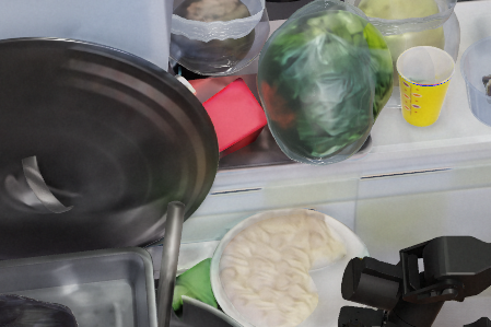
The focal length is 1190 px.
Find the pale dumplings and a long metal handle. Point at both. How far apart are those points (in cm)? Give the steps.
Pale dumplings: pixel (258, 272), depth: about 182.9 cm
Long metal handle: pixel (172, 261), depth: about 175.6 cm
Difference in the image plane: about 13.3 cm
Depth difference = 182.9 - 175.6 = 7.3 cm
Straight-line distance = sqrt(difference in the image plane^2 + depth difference^2) = sqrt(13.3^2 + 7.3^2) = 15.2 cm
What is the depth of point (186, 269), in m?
1.90
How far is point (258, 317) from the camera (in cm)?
177.8
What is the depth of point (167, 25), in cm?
160.8
